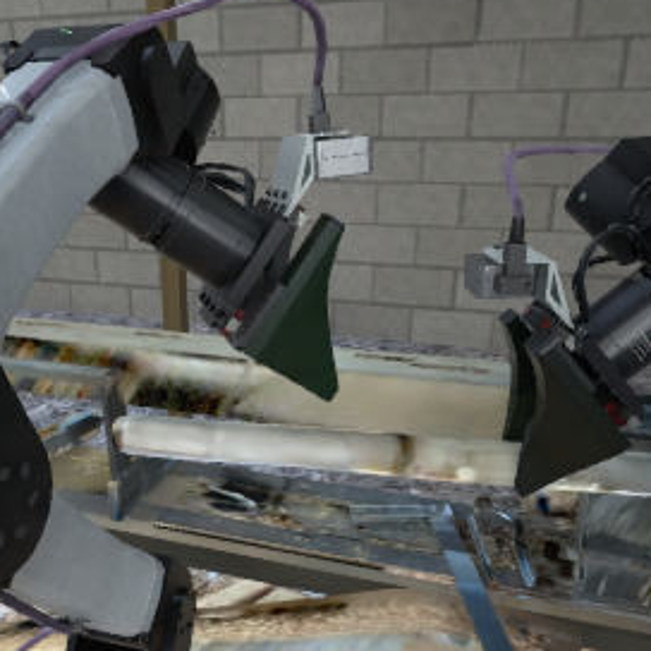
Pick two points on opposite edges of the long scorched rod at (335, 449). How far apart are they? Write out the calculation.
Physical size ≈ 29.5 cm
Endpoints: (112, 431), (516, 464)
Size in pixels = √((516 − 112)² + (464 − 431)²) = 405 px
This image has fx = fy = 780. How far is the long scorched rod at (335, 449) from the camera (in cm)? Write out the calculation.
Distance from the camera = focal length × physical size ÷ size in pixels = 780 × 29.5 ÷ 405 = 56.8 cm
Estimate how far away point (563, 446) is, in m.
0.540
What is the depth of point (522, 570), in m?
0.783
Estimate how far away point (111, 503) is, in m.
0.892
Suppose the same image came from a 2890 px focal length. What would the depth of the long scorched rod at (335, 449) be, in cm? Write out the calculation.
Distance from the camera = focal length × physical size ÷ size in pixels = 2890 × 29.5 ÷ 405 = 210.5 cm
